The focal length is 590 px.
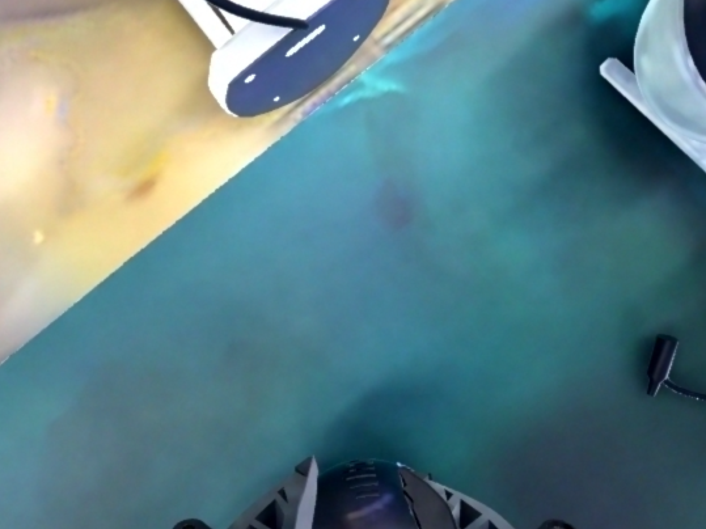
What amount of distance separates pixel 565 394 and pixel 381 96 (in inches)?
8.01

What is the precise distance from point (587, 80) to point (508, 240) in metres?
0.097

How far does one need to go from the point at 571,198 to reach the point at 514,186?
3.4cm

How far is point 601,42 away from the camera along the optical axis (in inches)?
12.92

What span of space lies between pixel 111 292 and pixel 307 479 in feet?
0.639

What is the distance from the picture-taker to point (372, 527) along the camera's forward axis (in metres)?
0.255

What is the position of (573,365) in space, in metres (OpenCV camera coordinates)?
(0.129, 0.060, 0.349)

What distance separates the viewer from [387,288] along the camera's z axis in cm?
33.3

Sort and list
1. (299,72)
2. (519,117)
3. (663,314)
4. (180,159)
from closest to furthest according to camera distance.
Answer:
(299,72) < (180,159) < (519,117) < (663,314)

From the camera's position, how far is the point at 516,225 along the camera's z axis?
1.102 feet

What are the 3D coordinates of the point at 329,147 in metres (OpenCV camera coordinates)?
(-0.013, -0.064, 0.321)

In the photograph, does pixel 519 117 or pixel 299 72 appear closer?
pixel 299 72

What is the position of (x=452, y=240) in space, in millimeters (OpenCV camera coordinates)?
(56, -14, 333)

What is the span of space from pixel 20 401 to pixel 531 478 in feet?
0.988

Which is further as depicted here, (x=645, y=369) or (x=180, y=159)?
(x=645, y=369)

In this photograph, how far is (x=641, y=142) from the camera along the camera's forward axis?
33.7cm

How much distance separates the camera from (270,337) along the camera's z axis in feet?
1.084

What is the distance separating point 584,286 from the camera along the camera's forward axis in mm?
344

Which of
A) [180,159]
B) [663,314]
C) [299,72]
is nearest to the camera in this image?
[299,72]

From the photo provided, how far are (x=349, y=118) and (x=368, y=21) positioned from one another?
0.217ft

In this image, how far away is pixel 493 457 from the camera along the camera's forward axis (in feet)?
1.152

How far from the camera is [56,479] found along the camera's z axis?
12.95 inches
